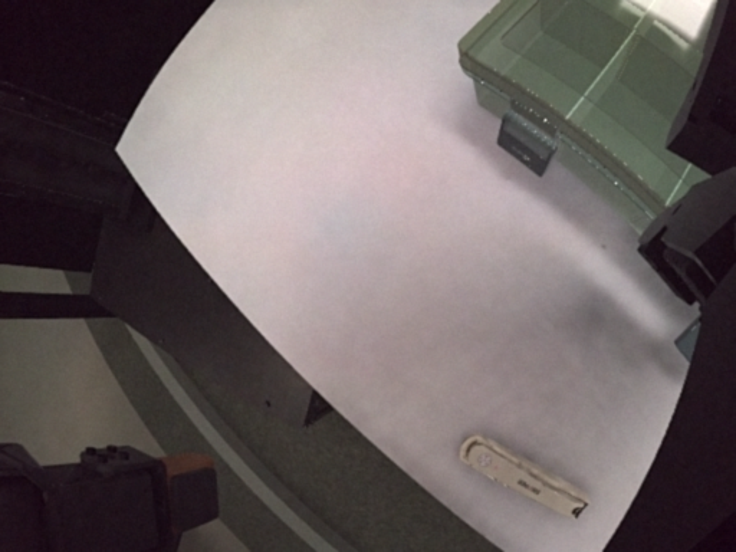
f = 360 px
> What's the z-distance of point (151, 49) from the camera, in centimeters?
~84.7 cm.
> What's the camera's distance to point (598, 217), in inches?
~5.4 in.
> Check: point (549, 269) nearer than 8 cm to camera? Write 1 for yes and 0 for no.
0
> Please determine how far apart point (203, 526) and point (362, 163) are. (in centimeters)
~142.9 cm.
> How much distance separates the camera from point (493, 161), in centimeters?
~15.6 cm.
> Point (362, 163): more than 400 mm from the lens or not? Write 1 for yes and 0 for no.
0
